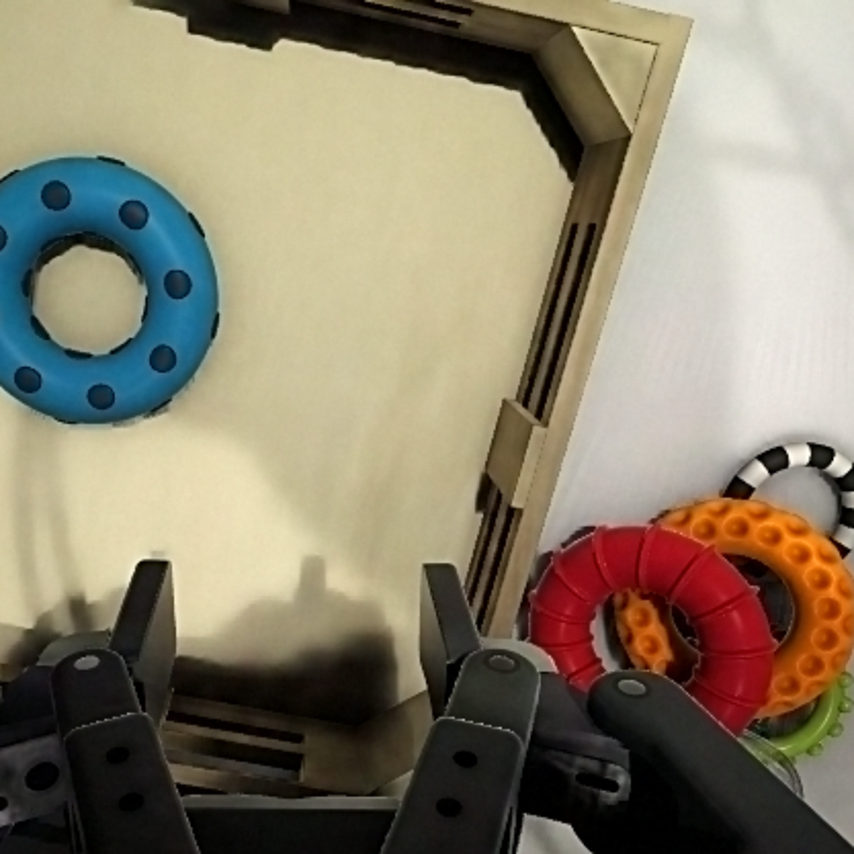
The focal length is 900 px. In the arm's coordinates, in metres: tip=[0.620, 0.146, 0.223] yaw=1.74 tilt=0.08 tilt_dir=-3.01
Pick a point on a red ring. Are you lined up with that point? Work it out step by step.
Red ring: at (564, 625)
Going straight down, the gripper lands at: (297, 420)
Gap right in the image ~ 0.108 m
Gap up in the image ~ -0.079 m
Image right, in the arm's axes = (cos(yaw), sin(yaw)) = (cos(1.74), sin(1.74)) = (-0.168, 0.986)
Image up, in the arm's axes = (-sin(yaw), cos(yaw)) = (-0.986, -0.168)
Move = gap right * image right + gap up * image up = 0.108 * (-0.168, 0.986) + (-0.079) * (-0.986, -0.168) = (0.060, 0.120) m
Goal = tip + move = (0.620, 0.146) + (0.060, 0.120) = (0.680, 0.266) m
Length of the move = sqrt(0.060**2 + 0.120**2) = 0.134 m
Lined up (within 0.02 m)? 0.134 >= 0.02, so no
